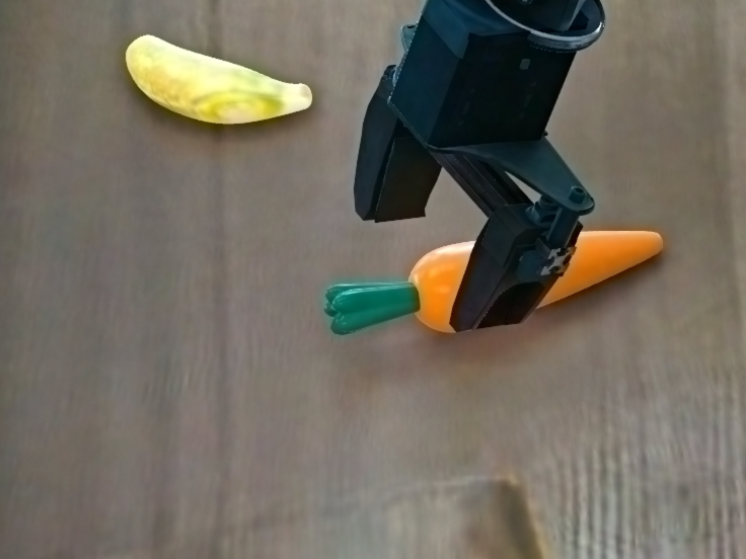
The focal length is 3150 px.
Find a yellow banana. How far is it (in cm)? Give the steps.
Pixel: (229, 90)
Edge pixels: (126, 62), (287, 113)
Size in the image = sqrt((287 - 126)^2 + (113 - 62)^2) = 169 px
True size: about 6.4 cm
Distance = focal length * true size / size in the image = 3150 * 6.4 / 169 = 119.3 cm
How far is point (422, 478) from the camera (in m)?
1.050
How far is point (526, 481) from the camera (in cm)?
104.7
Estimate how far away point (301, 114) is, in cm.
117.5
